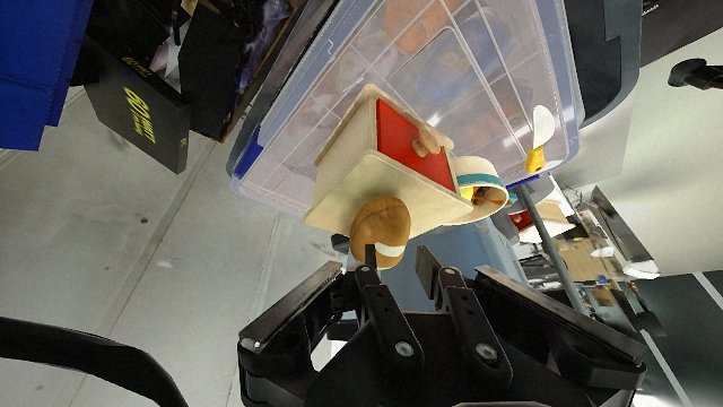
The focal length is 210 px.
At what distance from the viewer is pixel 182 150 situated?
0.41 m

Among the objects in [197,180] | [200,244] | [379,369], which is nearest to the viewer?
[379,369]

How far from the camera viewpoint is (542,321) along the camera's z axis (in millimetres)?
88

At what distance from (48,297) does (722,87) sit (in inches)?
67.88

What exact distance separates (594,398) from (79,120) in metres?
1.46

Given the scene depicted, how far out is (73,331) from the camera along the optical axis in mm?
35

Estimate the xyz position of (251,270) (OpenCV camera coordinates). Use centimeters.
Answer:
(-54.3, 33.1, 104.2)

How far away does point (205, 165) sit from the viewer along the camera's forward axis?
108.6 centimetres

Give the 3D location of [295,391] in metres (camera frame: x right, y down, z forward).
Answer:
(-0.020, 0.057, 0.065)

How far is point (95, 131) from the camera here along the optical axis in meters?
0.85

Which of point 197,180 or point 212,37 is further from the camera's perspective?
point 197,180

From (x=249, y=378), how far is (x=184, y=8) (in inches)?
16.91

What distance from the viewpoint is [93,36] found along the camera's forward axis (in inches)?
10.72

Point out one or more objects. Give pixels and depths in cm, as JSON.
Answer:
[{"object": "flat black box", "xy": [123, 105], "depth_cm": 35.7}, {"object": "wooden box", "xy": [356, 155], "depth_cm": 20.6}, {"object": "utensil", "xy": [536, 164], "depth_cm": 31.5}]

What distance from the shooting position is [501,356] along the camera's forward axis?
6.4cm

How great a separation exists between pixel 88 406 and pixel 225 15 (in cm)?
108.7

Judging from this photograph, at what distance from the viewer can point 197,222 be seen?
968mm

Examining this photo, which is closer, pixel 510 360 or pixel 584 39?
pixel 510 360
